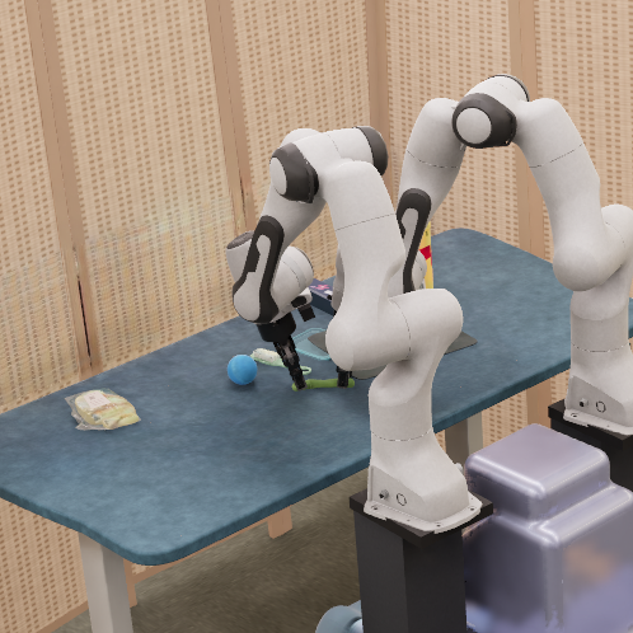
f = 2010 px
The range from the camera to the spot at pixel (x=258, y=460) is 3.85 m.
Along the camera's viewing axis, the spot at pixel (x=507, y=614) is 3.76 m out.
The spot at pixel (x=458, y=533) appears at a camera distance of 3.67 m.
